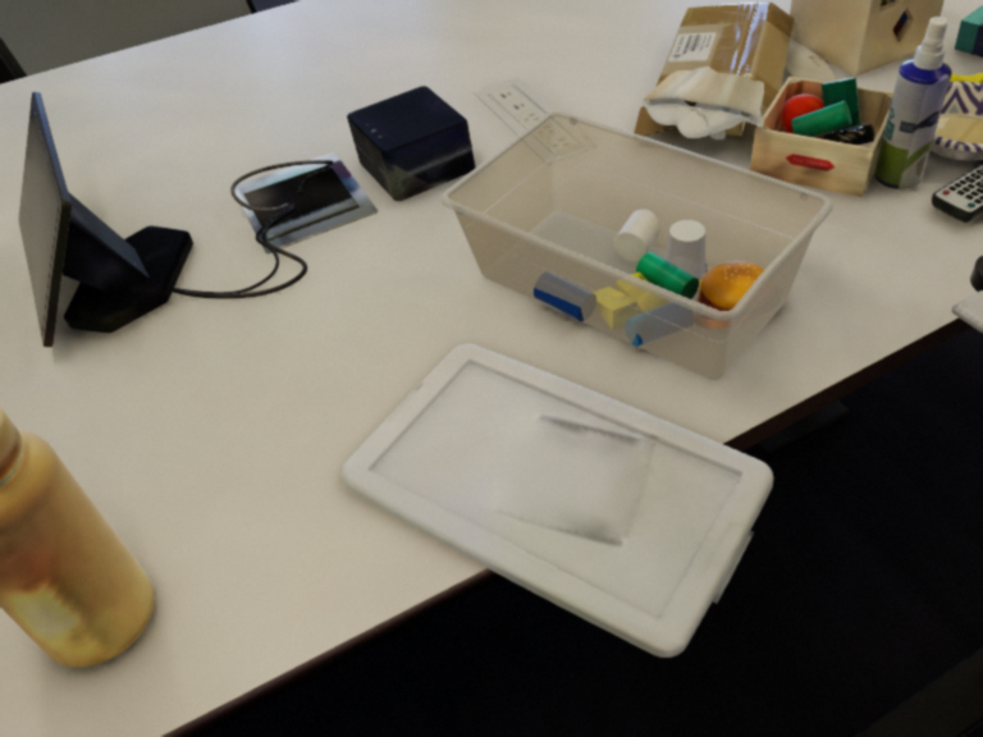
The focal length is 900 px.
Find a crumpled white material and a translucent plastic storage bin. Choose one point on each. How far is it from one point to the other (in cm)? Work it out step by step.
Crumpled white material: pixel (714, 111), depth ≈ 103.2 cm
Translucent plastic storage bin: pixel (553, 209), depth ≈ 105.6 cm
Difference across the image ≈ 21.3 cm
Depth difference = 105.6 - 103.2 = 2.4 cm
Distance = √(difference across the image² + depth difference²) = √(21.3² + 2.4²) = 21.4 cm
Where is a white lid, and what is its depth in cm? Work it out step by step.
Location: (494, 424)
Opposite edges: (403, 401), (733, 571)
Size in the image = √((733 - 403)² + (571 - 401)²) = 371 px
Real size ≈ 33.6 cm
Distance = focal length × real size / size in the image = 900 × 33.6 / 371 = 81.5 cm
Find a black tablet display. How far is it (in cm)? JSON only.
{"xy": [45, 207], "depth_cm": 94.2}
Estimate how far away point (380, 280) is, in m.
1.002
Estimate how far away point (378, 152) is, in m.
1.072
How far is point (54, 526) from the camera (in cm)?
60.7
